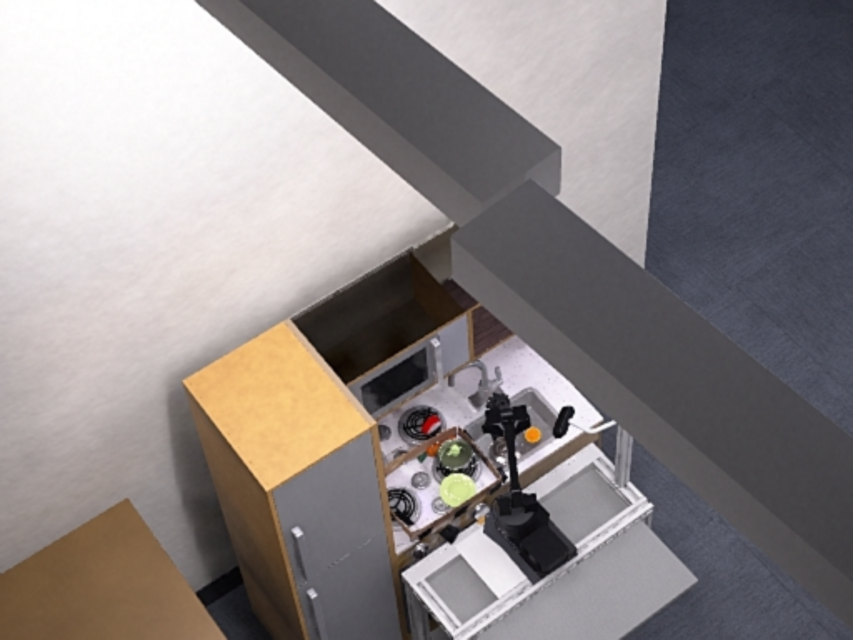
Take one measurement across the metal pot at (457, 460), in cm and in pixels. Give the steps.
Physical size ≈ 9.3 cm
Edge pixels: (442, 466), (470, 445)
Size in pixels = √((470 - 442)² + (466 - 445)²) = 35 px
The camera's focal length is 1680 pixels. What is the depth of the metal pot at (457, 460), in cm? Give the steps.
Depth = focal length · physical size / size in pixels = 1680 · 9.3 / 35 = 446.4 cm
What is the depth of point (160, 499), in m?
4.30
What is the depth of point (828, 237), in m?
5.48
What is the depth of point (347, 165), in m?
3.84
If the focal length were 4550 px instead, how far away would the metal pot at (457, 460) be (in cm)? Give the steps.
Depth = focal length · physical size / size in pixels = 4550 · 9.3 / 35 = 1209.0 cm
